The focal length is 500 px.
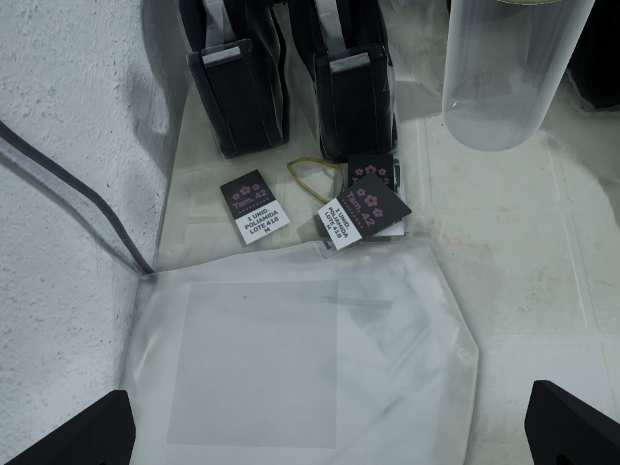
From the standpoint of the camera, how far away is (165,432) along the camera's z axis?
0.351m

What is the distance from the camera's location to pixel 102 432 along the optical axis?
9.8 cm

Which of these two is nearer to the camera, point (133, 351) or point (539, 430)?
point (539, 430)

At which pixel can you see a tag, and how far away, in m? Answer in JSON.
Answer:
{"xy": [365, 207], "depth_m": 0.400}

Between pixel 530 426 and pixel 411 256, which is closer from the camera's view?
pixel 530 426

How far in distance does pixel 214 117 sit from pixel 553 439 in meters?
0.372

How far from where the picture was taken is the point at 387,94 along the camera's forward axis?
0.376 metres

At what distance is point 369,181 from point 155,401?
0.776ft

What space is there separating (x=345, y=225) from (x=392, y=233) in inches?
1.47

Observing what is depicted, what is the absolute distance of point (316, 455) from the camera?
32.8 cm

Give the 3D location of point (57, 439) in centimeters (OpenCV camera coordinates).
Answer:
(-4.4, 3.6, 8.7)

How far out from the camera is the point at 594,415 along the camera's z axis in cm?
8.9

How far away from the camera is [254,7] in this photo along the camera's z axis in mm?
458

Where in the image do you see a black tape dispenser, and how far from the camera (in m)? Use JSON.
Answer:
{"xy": [254, 104], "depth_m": 0.418}

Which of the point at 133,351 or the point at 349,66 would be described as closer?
the point at 349,66

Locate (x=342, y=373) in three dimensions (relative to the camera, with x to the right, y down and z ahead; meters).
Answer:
(0.023, 0.098, 0.346)

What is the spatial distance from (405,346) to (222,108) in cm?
24.0

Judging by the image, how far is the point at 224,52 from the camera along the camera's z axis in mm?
367

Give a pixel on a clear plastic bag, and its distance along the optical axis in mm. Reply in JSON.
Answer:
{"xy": [264, 343], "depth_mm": 368}

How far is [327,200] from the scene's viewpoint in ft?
1.403
